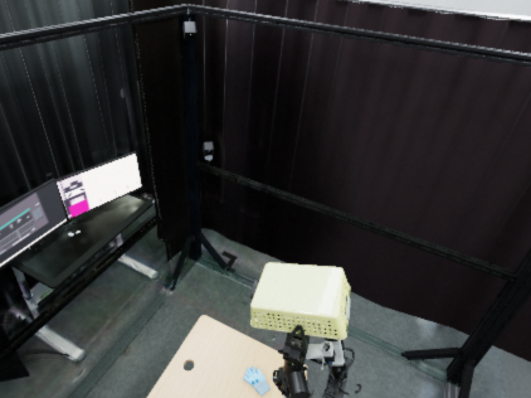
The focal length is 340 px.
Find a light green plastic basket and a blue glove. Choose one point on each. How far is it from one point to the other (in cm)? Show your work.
Light green plastic basket: at (318, 294), depth ≈ 101.2 cm
Blue glove: at (254, 379), depth ≈ 151.8 cm
Difference across the image ≈ 62.1 cm
Depth difference = 151.8 − 101.2 = 50.6 cm
Distance = √(difference across the image² + depth difference²) = √(62.1² + 50.6²) = 80.1 cm
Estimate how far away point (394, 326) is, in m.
2.452
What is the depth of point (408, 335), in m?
2.401
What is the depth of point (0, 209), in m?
1.651
